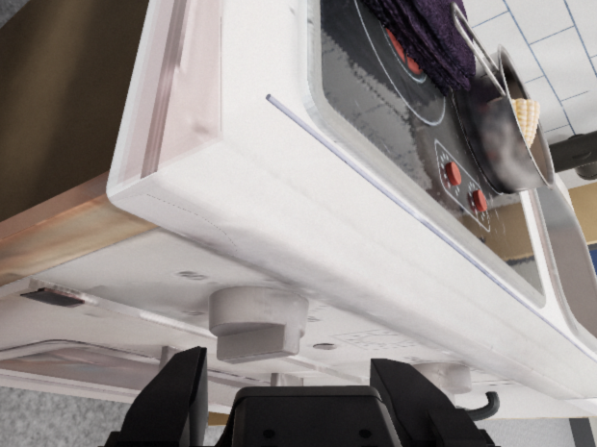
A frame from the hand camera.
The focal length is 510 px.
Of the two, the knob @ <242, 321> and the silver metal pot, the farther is the silver metal pot.
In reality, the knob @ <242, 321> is four centimetres wide.
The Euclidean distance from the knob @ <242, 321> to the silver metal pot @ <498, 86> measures twenty centimetres.
